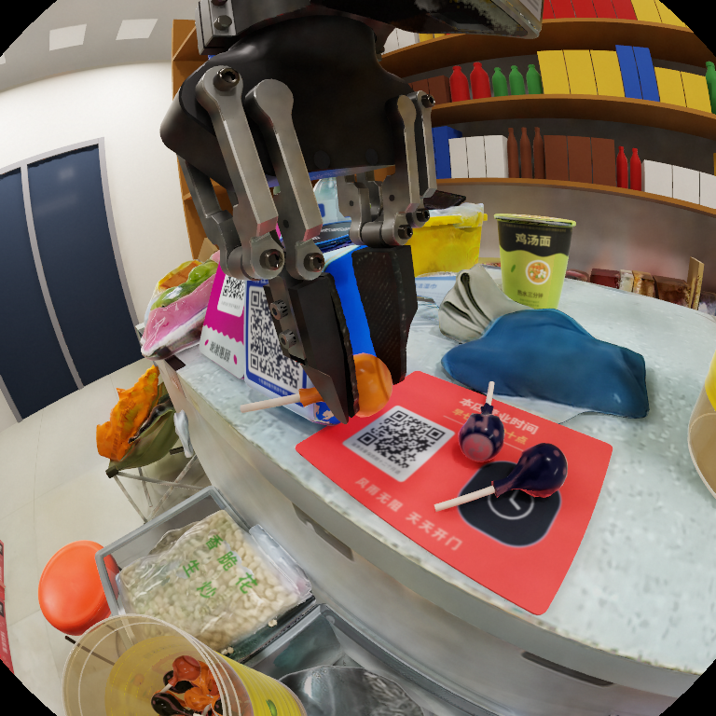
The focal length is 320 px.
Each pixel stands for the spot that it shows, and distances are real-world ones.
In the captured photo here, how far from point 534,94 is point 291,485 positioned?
4.337 feet

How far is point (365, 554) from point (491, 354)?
165 mm

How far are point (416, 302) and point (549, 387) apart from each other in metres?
0.141

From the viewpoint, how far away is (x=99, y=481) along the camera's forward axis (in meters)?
1.257

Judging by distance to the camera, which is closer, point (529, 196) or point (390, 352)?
point (390, 352)

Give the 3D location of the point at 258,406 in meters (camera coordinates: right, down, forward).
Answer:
(-0.044, 0.021, 0.136)

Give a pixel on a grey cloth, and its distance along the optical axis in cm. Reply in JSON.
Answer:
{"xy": [476, 296], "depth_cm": 29.0}

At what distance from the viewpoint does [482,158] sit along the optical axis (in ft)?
3.336

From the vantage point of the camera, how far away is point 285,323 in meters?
0.098

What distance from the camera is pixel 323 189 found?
34.9cm

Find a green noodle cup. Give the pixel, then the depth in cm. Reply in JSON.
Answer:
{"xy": [520, 241], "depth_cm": 32.0}

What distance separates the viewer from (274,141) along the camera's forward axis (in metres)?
0.062

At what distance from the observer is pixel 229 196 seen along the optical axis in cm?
8.9

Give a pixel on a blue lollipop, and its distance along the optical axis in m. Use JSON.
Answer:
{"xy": [530, 475], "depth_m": 0.126}

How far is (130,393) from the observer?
1.052 metres

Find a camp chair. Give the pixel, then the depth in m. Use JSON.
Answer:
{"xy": [144, 442], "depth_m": 1.118}

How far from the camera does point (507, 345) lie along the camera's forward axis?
0.240 metres

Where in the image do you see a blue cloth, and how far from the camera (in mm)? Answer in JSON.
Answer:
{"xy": [549, 371], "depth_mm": 205}

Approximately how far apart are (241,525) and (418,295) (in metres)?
0.437

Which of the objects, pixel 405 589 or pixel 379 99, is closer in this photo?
pixel 379 99

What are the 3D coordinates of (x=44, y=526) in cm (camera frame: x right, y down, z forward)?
(-160.7, 86.2, 91.8)
